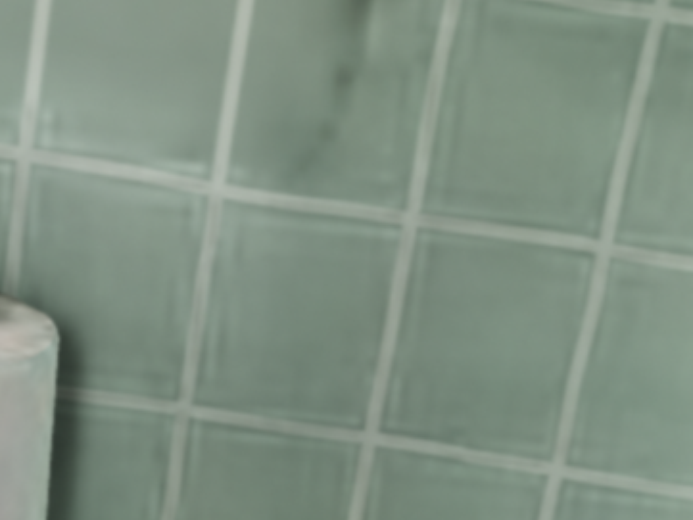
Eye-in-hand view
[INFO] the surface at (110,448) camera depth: 278 millimeters.
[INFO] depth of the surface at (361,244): 272 millimeters.
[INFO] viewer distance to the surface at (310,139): 267 millimeters.
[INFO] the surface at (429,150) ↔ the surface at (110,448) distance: 89 millimeters.
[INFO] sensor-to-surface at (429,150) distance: 268 millimeters.
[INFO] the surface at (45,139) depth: 265 millimeters.
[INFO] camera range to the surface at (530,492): 283 millimeters.
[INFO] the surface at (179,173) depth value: 267 millimeters.
